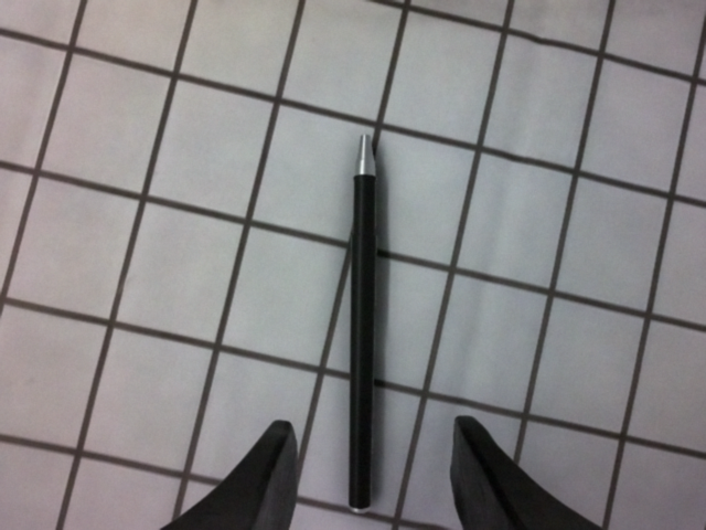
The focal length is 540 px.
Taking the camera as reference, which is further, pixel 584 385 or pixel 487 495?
pixel 584 385

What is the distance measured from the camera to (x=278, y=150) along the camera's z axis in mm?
199

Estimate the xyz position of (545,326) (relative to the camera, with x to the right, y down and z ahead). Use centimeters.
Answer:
(7.2, 2.3, 20.1)

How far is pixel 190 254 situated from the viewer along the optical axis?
196 mm

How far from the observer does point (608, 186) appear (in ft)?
0.675

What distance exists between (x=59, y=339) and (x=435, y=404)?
138 mm

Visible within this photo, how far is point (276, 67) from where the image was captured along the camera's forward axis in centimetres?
20.1

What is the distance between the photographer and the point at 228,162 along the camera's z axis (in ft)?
0.651

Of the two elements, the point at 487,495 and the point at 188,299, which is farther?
the point at 188,299

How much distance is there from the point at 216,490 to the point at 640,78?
207 mm

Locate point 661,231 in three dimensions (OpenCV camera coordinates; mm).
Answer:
(119, -13, 206)

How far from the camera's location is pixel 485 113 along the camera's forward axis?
203mm

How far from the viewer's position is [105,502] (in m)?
0.191

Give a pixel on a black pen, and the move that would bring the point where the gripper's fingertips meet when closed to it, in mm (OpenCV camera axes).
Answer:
(360, 451), offset (-3, 10, 28)

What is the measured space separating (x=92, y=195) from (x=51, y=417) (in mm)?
81

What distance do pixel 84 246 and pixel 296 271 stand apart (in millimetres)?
77

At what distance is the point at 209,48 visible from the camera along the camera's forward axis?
7.88 inches
